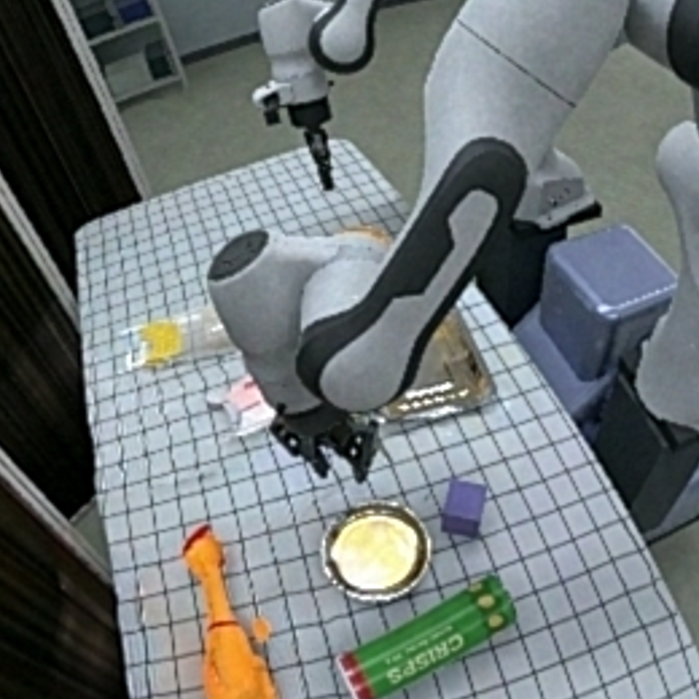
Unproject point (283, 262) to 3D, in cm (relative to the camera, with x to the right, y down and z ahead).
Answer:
(-5.6, -7.6, 54.6)

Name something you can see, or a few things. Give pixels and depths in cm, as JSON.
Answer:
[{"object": "silver round plate", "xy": [383, 563], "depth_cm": 77.9}, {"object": "orange rubber chicken", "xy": [227, 668], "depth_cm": 63.7}]

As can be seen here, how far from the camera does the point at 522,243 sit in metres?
1.204

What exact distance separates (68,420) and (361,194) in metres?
0.891

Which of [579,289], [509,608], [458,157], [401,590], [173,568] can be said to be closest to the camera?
[458,157]

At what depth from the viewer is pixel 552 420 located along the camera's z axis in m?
0.902

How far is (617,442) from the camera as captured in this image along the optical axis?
3.255 feet

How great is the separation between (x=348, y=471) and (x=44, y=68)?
1.461 metres

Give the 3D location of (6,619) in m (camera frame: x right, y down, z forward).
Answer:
(-0.423, 0.351, 0.660)

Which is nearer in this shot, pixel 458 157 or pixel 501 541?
pixel 458 157

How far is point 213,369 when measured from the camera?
103.1 centimetres

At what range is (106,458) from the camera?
3.044 feet

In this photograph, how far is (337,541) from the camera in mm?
804

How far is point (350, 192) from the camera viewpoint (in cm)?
133.6

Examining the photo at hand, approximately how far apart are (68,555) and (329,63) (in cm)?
84.7

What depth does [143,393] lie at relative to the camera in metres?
1.013

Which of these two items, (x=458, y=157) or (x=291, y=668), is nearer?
(x=458, y=157)

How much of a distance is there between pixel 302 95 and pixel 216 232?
41.9 centimetres
